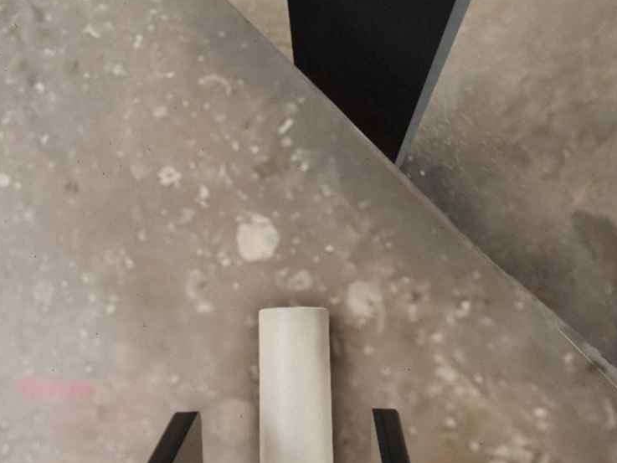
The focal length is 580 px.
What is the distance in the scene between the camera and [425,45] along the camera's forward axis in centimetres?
44.2

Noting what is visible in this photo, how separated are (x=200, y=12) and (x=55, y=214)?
0.306 ft

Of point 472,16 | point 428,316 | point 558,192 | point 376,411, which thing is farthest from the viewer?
point 472,16

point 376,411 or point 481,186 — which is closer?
point 376,411

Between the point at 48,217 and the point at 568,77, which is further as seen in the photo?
the point at 568,77

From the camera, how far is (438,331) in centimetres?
19.5

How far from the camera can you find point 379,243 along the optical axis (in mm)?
202

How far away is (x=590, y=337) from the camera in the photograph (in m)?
0.937

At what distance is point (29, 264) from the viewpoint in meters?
0.203

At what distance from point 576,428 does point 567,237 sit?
858 mm

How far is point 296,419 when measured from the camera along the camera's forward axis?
16.9cm

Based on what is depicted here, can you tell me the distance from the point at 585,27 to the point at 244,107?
1.037m

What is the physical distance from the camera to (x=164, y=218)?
0.205 metres

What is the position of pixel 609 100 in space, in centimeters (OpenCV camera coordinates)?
(52.6, -22.8, 101.9)

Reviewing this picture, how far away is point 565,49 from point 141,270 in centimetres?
104.2

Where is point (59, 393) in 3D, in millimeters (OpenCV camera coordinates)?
(-83, 54, 194)

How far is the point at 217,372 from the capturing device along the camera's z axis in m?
0.194
